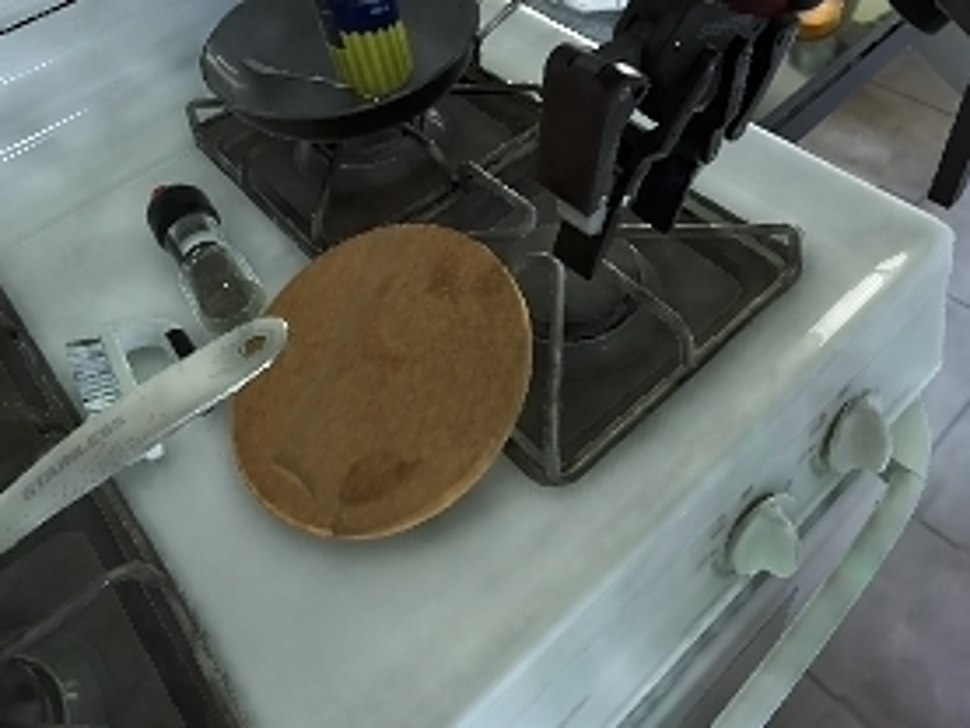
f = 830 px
Depth reading at the burner knob near column 775, row 512?
=> 0.445 m
Does the burner knob near column 775, row 512 have a width larger than 0.01 m?
=> yes
